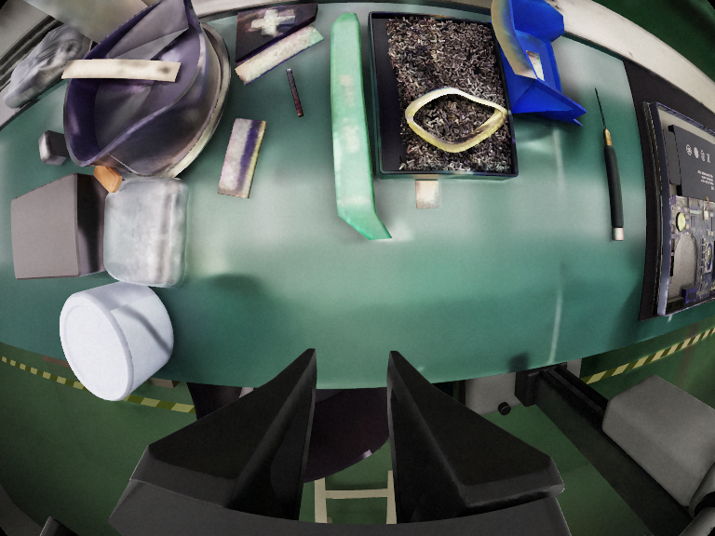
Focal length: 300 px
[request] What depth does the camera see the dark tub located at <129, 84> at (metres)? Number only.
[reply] 0.17
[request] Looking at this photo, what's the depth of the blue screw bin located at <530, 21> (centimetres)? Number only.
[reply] 18
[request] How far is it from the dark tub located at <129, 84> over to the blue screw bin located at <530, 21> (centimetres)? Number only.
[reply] 35
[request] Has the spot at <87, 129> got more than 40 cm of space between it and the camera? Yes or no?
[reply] no
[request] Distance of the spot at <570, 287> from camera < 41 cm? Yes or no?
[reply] yes
